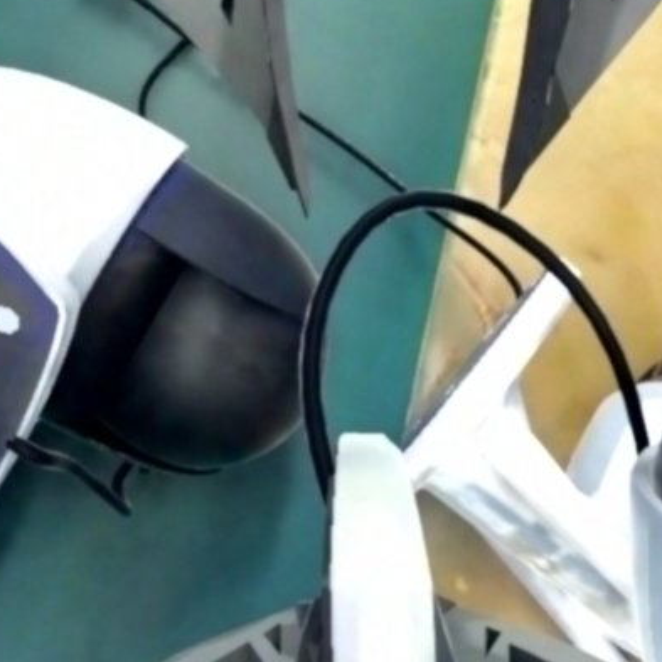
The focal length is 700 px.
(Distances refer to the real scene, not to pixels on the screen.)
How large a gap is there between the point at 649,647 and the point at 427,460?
121 millimetres

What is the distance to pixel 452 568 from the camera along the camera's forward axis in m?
0.29

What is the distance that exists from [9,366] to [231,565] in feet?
0.53

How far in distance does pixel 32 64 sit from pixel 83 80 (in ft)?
0.07

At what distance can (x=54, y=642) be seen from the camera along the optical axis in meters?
0.25

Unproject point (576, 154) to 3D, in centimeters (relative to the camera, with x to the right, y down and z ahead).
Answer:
(13.2, -9.3, 39.7)

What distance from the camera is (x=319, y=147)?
1.186 ft

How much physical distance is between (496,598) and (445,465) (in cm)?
8.9

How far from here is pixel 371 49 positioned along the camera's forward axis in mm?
393

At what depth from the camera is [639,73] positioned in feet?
1.42

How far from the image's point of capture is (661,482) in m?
0.12

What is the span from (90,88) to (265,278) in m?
0.18

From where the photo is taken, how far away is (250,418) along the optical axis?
221mm

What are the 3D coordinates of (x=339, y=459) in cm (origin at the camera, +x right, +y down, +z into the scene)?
(0.1, 2.3, 12.1)

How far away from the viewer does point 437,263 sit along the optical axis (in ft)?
1.17

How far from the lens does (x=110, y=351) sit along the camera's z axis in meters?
0.21

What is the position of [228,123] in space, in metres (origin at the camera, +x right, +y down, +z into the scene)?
(-0.049, -0.096, 0.352)
